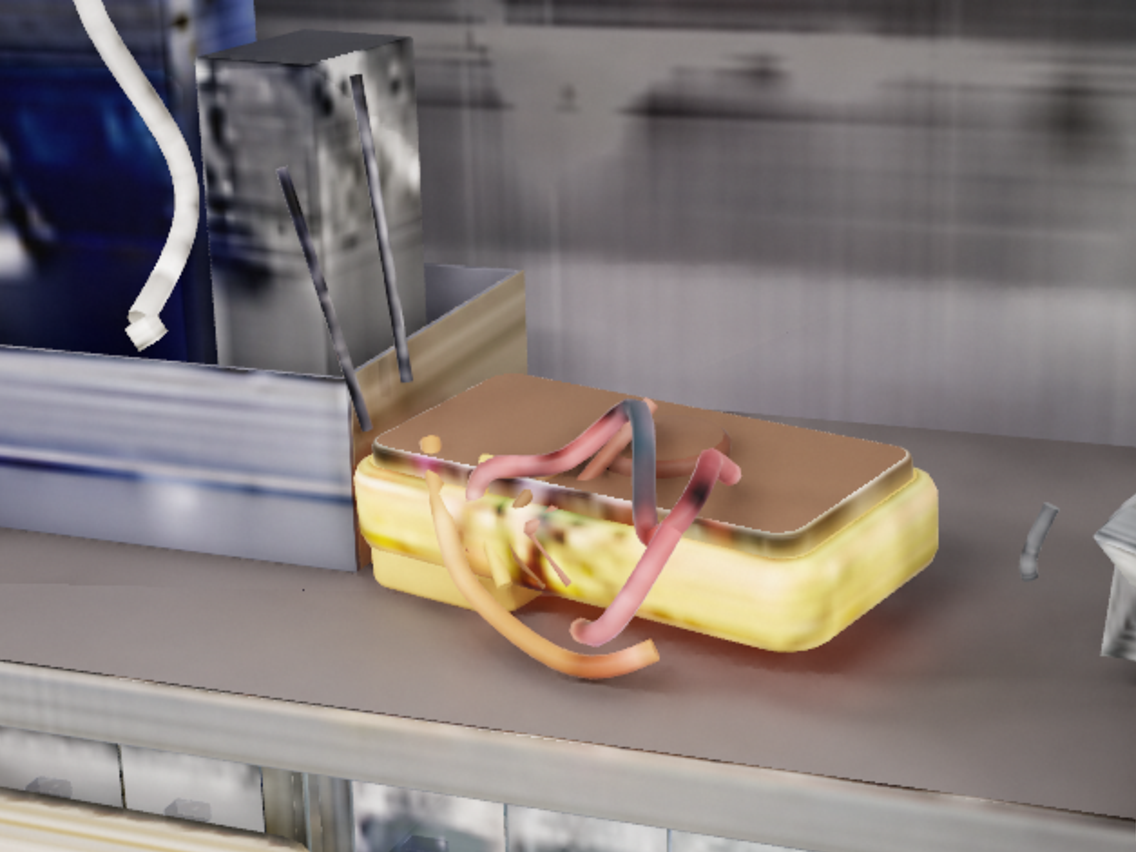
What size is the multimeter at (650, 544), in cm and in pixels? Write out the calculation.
Actual span ≈ 17.9 cm
Edges: (355, 488), (892, 591)
Span in pixels = √((892 - 355)² + (591 - 488)²) = 547 px
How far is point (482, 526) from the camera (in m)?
0.785
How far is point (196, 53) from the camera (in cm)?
90.1
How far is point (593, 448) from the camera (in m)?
0.771
